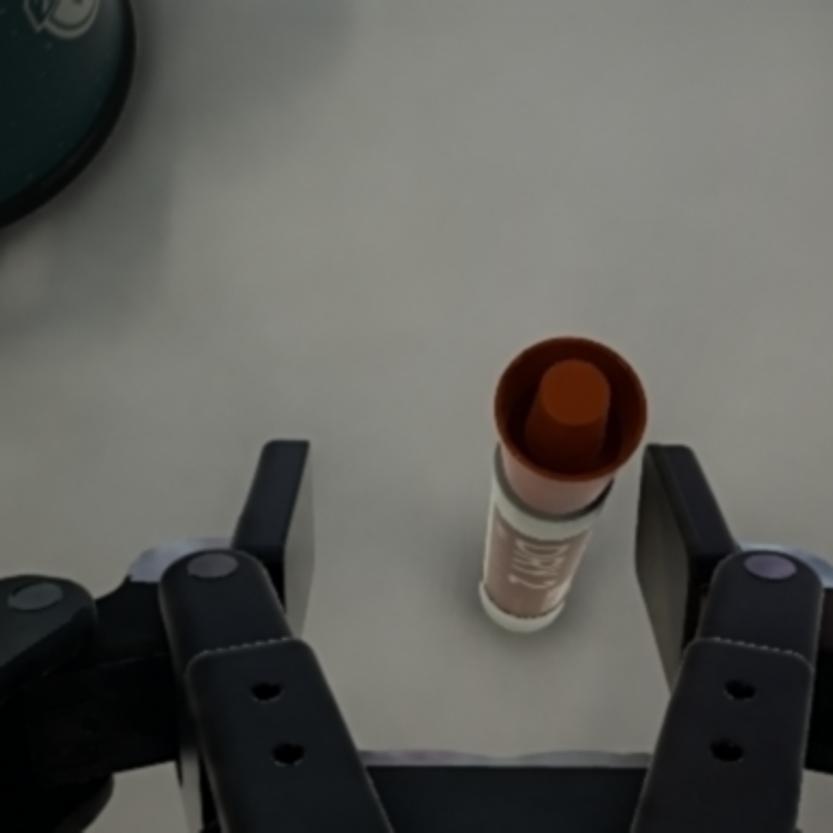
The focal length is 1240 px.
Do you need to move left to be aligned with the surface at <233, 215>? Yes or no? yes
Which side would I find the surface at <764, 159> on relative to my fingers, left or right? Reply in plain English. My answer: right.
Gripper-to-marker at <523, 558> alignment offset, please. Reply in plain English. 0.8 cm to the right and 1.4 cm down.
